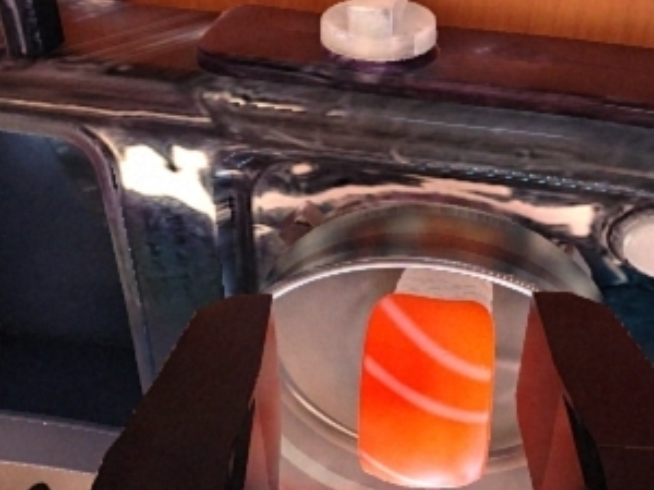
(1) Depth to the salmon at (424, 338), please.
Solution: 15.8 cm.
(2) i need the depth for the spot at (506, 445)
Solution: 20.5 cm.
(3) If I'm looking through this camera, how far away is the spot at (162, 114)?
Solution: 17.0 cm.
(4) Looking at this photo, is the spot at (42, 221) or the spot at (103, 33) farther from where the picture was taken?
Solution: The spot at (42, 221).
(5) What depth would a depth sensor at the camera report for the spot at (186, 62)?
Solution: 17.5 cm.
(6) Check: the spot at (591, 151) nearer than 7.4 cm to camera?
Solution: No.
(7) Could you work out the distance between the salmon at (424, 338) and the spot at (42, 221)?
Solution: 14.1 cm.
